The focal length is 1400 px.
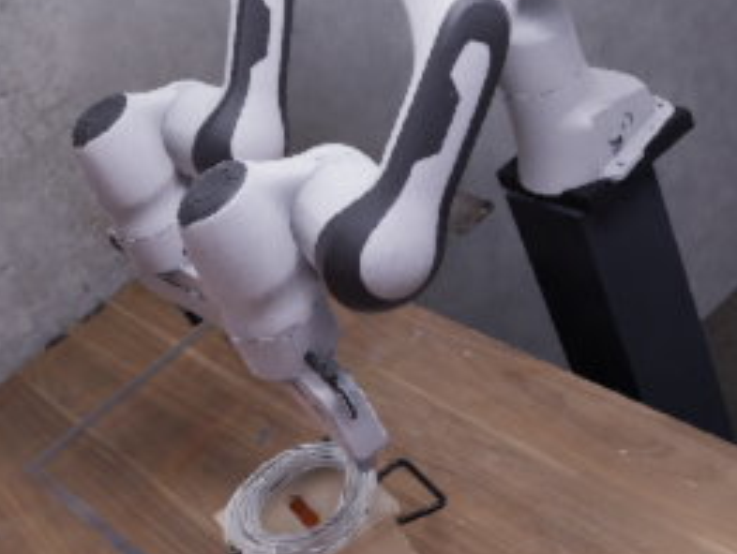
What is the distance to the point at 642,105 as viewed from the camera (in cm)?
186.1

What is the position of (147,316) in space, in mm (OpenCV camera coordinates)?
(-318, 57, 2007)

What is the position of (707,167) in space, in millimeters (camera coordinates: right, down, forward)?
(663, -214, 2801)

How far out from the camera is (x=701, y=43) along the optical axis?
2.70m

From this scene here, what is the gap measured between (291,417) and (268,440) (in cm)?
4.1

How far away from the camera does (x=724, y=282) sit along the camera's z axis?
2924mm

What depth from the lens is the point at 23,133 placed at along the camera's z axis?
1.94 meters

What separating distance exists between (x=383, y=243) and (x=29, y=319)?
1.08m

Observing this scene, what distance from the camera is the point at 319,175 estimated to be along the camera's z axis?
1.14 m

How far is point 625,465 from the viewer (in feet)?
4.73

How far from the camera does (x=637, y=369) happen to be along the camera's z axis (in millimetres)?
1969

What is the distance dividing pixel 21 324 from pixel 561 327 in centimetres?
78.0

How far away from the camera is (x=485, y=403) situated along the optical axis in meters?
1.59

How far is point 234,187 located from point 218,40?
101.9cm

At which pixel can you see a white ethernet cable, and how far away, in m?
(263, 487), 1.408 m
